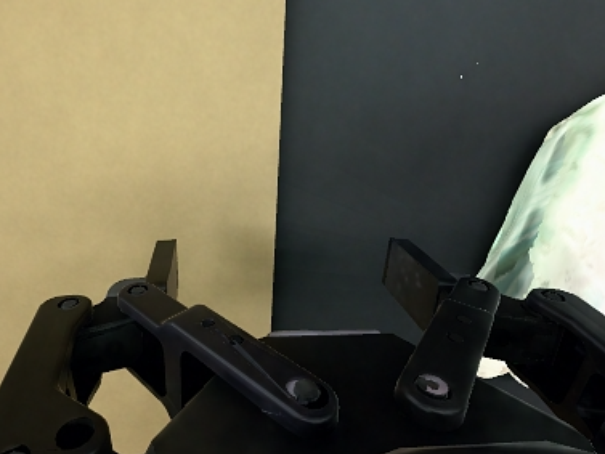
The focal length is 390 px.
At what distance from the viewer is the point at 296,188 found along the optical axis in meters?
0.199

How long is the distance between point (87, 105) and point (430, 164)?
0.167 meters

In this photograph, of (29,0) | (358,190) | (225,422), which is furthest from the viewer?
(358,190)

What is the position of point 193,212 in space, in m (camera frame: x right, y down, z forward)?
(-0.055, -0.007, 0.187)

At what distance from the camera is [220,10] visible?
16.0 cm

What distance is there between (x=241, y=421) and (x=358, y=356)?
0.033 m

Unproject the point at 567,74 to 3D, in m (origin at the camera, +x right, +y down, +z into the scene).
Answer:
(0.119, -0.071, 0.211)

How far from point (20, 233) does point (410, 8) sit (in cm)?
20.9

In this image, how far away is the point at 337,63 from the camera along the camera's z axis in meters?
0.183

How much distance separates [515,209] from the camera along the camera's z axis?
224mm

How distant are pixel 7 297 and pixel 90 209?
0.070 m

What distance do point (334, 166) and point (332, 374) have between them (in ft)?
0.423

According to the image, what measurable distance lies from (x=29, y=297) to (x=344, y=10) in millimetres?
208

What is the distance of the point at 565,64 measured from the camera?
0.209 meters

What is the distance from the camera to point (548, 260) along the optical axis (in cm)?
21.3

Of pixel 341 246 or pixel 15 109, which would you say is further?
pixel 341 246

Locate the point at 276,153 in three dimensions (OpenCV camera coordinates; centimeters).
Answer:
(-1.4, -3.5, 18.5)

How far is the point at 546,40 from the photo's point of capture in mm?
203

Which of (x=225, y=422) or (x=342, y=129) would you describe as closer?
(x=225, y=422)

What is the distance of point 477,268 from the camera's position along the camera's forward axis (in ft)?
0.790

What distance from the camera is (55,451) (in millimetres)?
57

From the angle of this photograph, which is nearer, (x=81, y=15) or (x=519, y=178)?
(x=81, y=15)

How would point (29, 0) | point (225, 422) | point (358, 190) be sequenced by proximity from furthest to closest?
point (358, 190) → point (29, 0) → point (225, 422)
